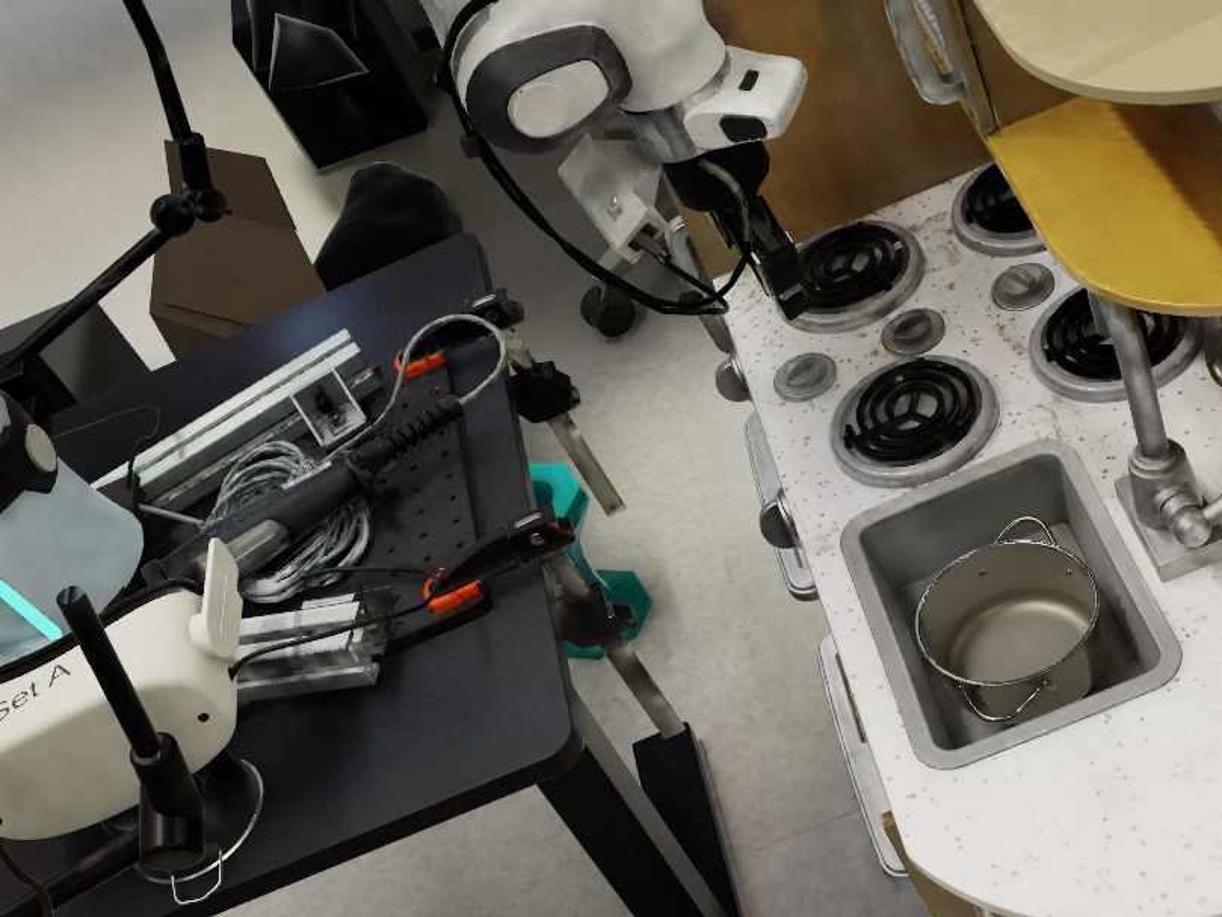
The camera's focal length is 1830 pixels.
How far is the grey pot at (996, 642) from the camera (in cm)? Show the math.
Actual size ≈ 12.7 cm
Opposite edges: (943, 681), (1093, 575)
Apparent size = sqrt((1093 - 943)^2 + (681 - 575)^2) = 184 px
Distance = focal length * actual size / apparent size = 1830 * 12.7 / 184 = 126.3 cm
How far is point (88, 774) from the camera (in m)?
1.087
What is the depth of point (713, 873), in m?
1.854
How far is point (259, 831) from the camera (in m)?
1.156
